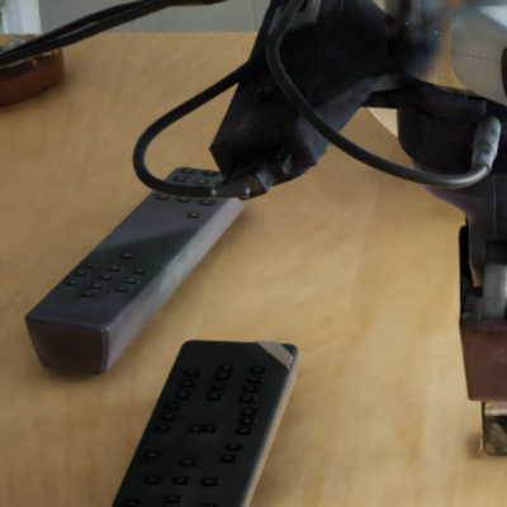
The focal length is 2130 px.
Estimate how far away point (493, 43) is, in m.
0.78
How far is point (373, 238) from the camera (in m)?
1.10
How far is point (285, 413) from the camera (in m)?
0.96
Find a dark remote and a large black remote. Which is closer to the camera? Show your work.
Dark remote: at (123, 276), depth ≈ 102.7 cm
Large black remote: at (217, 394), depth ≈ 92.9 cm
Comparison: 92.9 < 102.7
Closer: large black remote
